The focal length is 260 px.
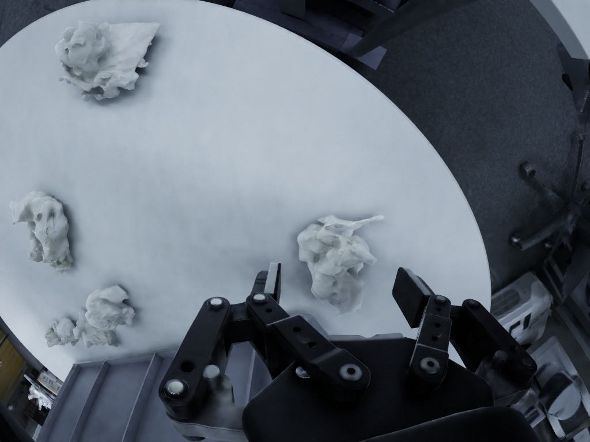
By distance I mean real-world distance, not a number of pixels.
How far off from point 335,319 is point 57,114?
308 mm

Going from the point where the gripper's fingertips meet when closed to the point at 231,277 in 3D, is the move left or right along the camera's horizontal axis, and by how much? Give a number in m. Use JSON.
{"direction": "left", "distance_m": 0.080}

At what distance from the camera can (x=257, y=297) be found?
4.21 inches

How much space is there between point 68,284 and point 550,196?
1.762 m

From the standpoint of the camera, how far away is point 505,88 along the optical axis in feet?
2.204

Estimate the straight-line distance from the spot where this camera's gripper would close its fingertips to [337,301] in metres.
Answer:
0.024

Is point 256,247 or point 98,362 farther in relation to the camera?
point 98,362

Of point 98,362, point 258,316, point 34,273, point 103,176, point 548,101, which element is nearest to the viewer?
point 258,316

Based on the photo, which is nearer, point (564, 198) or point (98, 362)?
point (98, 362)

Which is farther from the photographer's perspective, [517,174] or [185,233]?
[517,174]

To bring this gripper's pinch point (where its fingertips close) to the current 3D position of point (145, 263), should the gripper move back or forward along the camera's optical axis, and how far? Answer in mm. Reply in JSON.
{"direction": "forward", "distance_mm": 37}

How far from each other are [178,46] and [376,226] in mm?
179

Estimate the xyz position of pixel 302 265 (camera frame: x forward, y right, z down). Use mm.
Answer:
(195, 6, 34)

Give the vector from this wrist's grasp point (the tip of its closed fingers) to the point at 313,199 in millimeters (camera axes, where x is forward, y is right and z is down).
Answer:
(4, -16, -48)

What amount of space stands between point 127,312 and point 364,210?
0.255 meters

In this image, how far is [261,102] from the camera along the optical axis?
0.139 metres

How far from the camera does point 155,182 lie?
16.4 cm

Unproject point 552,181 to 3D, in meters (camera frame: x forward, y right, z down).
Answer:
(0.825, 1.316, -0.204)

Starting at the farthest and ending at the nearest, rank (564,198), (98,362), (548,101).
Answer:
(564,198), (548,101), (98,362)

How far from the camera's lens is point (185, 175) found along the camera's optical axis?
161mm

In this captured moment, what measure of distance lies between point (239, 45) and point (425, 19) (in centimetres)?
26.9

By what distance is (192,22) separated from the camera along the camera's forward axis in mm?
112

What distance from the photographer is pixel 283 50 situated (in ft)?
0.404

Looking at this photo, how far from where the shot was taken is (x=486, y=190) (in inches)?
34.88

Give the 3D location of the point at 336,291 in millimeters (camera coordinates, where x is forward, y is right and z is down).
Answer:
(162, 27, 46)

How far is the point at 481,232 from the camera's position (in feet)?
3.235
